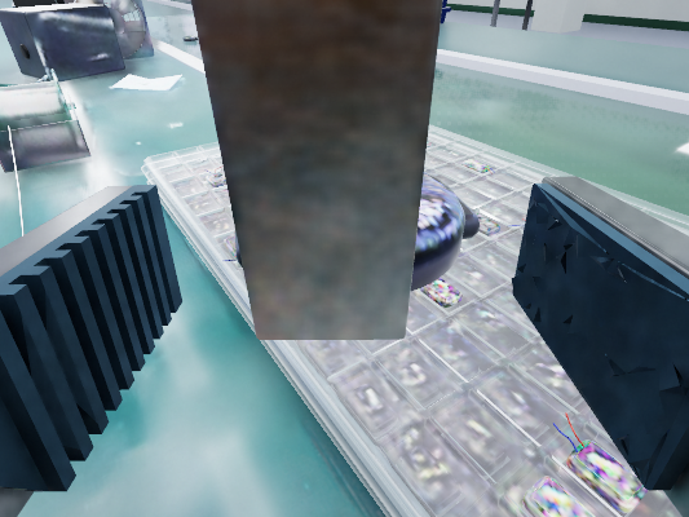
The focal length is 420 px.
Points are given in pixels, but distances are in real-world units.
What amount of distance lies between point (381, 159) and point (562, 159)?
1.696 ft

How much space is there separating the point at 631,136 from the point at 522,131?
13.2 cm

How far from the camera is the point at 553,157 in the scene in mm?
498

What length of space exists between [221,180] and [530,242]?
320 mm

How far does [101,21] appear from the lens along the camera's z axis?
2.619 ft

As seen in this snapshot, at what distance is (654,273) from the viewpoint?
4.5cm

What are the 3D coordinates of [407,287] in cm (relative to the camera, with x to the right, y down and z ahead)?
(0.9, 0.4, 6.0)

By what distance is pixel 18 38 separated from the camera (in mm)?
761

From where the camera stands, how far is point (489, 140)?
0.547m

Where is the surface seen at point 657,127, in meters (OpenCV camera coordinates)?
(0.420, -0.176, 0.579)

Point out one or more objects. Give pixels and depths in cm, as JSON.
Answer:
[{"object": "solder spool holder", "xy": [51, 129], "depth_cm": 43.8}, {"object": "white paper", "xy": [162, 85], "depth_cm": 72.7}, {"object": "small multicoloured block", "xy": [626, 485], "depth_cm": 14.7}]

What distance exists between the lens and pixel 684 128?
0.573 m

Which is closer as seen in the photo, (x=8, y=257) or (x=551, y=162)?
(x=8, y=257)

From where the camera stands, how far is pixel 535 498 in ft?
0.471

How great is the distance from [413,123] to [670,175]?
533 millimetres

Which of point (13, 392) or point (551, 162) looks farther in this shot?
point (551, 162)

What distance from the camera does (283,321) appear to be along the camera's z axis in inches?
2.52

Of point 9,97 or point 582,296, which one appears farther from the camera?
point 9,97
